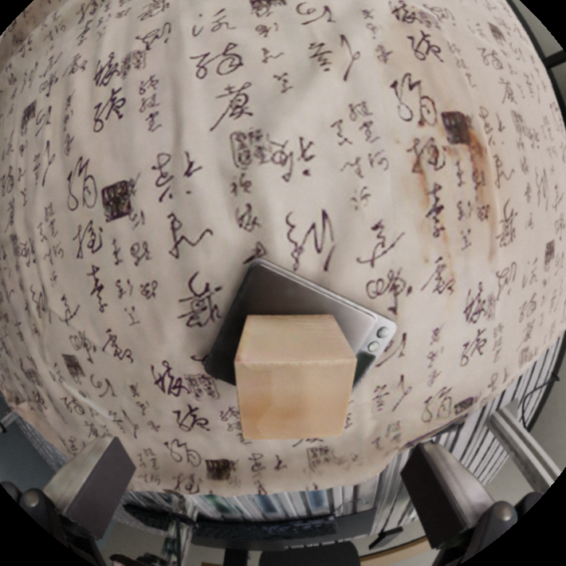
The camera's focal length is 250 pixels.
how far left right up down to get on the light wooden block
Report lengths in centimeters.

1.9 centimetres right / 1.0 centimetres up.

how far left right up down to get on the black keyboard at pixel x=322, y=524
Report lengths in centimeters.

8.3 centimetres right / 41.8 centimetres down.

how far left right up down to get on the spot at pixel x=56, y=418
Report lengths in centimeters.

35.7 centimetres left / 21.8 centimetres down.

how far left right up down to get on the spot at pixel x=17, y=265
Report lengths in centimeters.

31.9 centimetres left / 3.8 centimetres up.

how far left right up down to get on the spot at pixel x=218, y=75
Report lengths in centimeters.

4.3 centimetres left / 19.6 centimetres up.

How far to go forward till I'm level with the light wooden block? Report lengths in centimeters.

3.4 centimetres.

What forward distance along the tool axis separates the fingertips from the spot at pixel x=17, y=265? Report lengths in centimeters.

11.4 centimetres.

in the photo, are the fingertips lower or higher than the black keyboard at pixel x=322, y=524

Higher.

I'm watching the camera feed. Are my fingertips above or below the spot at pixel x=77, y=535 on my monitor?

Above.

